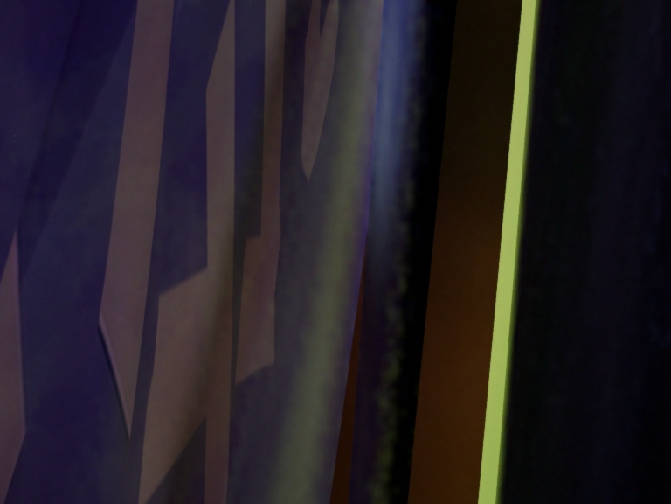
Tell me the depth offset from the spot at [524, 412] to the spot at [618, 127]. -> -42 cm.
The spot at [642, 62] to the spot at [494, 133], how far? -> 133 cm.
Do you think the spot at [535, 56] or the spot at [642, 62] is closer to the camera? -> The spot at [642, 62].
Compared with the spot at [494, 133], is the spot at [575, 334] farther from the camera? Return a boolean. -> False
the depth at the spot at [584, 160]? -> 143 cm.
